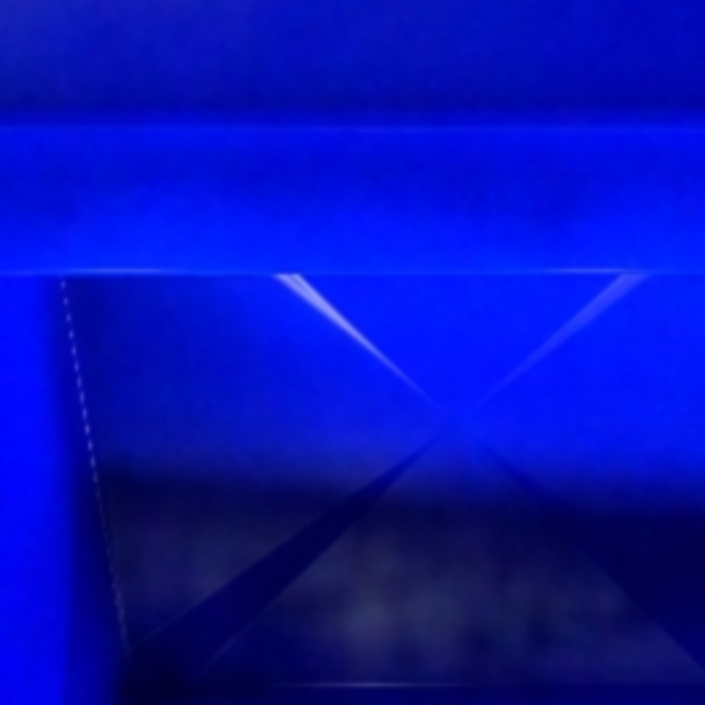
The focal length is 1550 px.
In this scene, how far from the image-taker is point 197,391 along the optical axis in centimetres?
11.9

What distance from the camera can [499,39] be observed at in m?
0.08

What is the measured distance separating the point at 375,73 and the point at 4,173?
0.02 m

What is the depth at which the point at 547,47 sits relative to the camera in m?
0.08

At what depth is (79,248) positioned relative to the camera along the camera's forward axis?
78mm

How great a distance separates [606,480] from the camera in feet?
0.41

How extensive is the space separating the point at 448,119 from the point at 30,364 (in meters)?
0.05

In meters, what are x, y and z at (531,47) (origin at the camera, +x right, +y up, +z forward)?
(0.009, 0.015, 0.077)

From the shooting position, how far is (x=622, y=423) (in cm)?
12.0

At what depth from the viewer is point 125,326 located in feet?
0.38

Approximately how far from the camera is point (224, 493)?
126 mm

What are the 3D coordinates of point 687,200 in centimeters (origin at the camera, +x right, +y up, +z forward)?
(1.6, 0.7, 7.5)

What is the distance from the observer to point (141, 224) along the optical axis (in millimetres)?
77

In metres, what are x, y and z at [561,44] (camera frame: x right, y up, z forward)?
(0.011, 0.016, 0.077)
